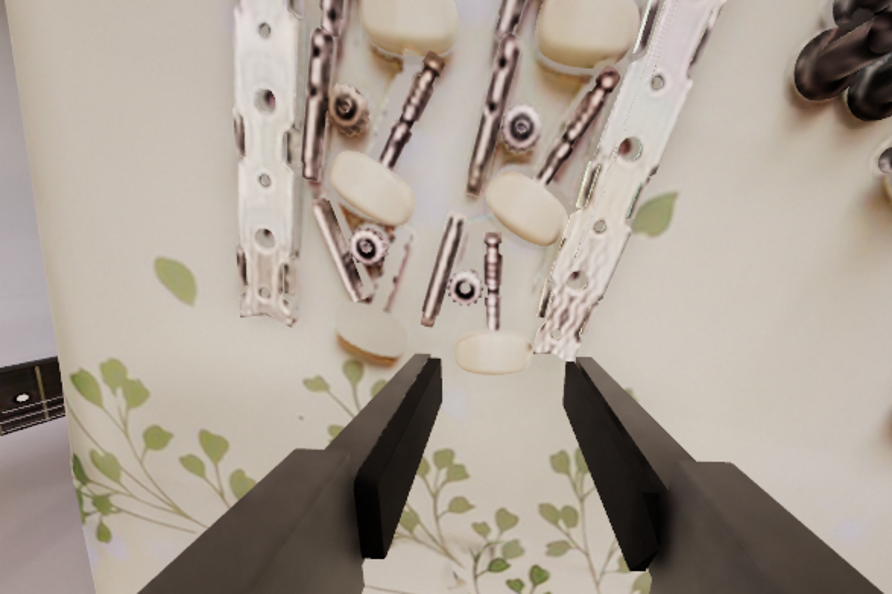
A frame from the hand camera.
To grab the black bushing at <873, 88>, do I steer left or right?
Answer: right
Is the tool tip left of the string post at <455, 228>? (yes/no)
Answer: No
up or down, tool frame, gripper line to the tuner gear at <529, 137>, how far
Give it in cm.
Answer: 6.0 up
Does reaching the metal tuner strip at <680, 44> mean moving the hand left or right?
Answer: right
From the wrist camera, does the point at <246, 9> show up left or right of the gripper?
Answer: left
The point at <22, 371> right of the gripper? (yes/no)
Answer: No
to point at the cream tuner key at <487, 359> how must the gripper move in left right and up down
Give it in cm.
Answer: 0.4 left and 0.1 up
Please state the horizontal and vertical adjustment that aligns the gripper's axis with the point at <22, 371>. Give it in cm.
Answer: 36.4 left and 5.9 down
